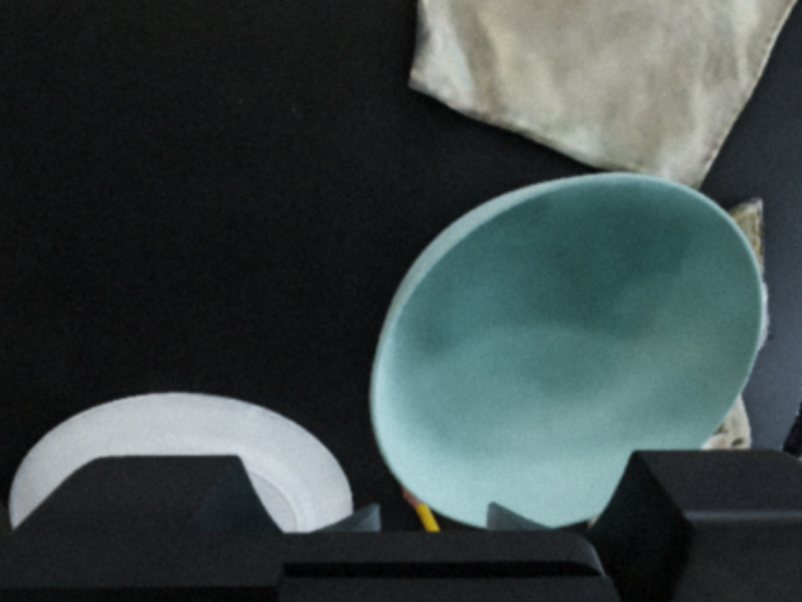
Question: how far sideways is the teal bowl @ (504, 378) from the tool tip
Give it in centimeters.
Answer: Right 4.5 centimeters.

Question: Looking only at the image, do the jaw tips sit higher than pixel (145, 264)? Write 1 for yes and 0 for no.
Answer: 0.

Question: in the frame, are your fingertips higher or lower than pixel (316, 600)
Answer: Higher.

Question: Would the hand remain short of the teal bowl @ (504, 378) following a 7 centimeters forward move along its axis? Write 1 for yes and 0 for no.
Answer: 1

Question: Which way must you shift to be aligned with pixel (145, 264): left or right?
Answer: Left.

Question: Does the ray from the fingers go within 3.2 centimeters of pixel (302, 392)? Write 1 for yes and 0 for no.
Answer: 0

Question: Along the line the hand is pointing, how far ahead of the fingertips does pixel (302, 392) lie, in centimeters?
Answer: 8.6 centimeters.

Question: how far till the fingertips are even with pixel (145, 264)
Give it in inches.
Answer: 3.0 inches.

